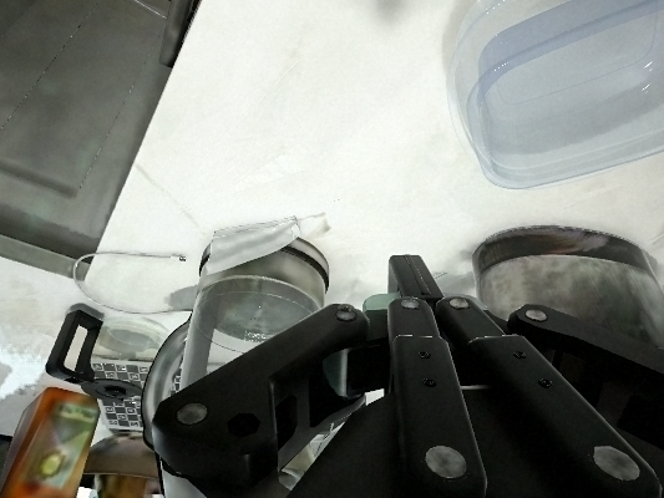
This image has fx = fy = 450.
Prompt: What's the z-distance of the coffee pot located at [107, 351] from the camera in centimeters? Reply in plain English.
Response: The coffee pot located at [107, 351] has a depth from the camera of 60.9 cm.

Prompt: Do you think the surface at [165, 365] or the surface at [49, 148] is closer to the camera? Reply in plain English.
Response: Looking at the surface at [165, 365] and the surface at [49, 148], what sits nearer the lens is the surface at [165, 365].

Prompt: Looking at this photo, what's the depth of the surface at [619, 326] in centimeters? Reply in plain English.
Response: Measured from the camera, the surface at [619, 326] is 40.8 cm away.

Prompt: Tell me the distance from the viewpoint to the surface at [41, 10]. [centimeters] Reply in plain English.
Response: The depth at the surface at [41, 10] is 80.6 cm.

